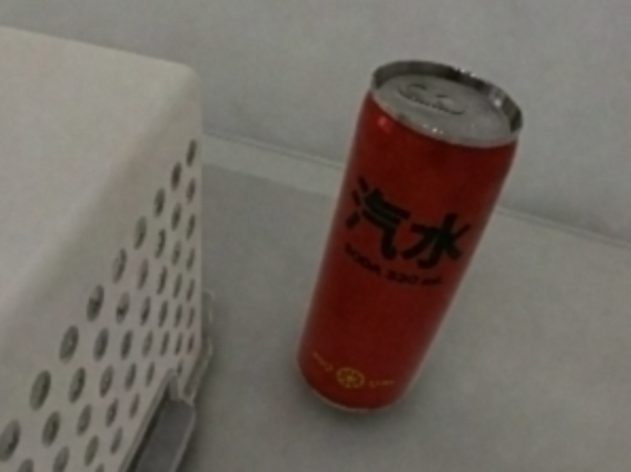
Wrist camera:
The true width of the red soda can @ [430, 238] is 5.4 centimetres.
